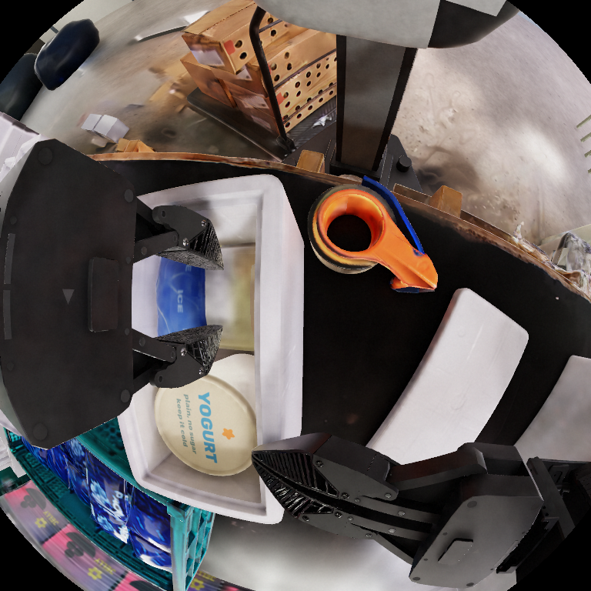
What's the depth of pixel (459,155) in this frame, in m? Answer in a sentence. From the lens, pixel (459,155) is about 1.052 m away.
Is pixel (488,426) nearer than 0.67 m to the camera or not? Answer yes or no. yes
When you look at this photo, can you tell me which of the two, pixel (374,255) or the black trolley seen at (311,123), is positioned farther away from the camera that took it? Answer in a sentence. Seen from the camera, of pixel (374,255) and the black trolley seen at (311,123) the further one is the black trolley seen at (311,123).
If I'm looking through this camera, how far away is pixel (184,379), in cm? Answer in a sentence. Pixel (184,379) is at a depth of 12.5 cm.
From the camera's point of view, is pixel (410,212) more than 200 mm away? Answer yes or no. yes
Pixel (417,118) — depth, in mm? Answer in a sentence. Pixel (417,118) has a depth from the camera of 1084 mm.
